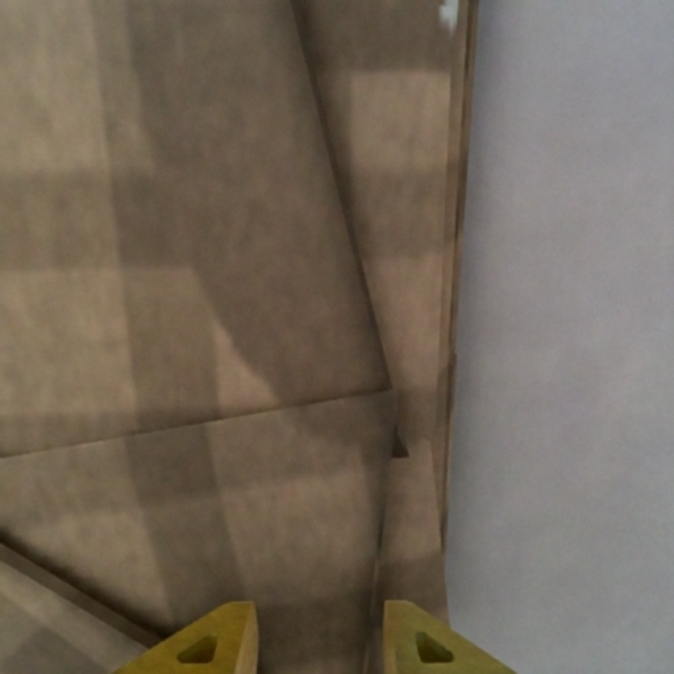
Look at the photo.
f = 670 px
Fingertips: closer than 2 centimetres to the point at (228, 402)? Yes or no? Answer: no
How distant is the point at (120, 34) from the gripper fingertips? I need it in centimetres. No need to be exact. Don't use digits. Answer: ten centimetres
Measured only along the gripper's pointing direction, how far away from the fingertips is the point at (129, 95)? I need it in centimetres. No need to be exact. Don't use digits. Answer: four centimetres
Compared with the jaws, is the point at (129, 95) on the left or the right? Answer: left
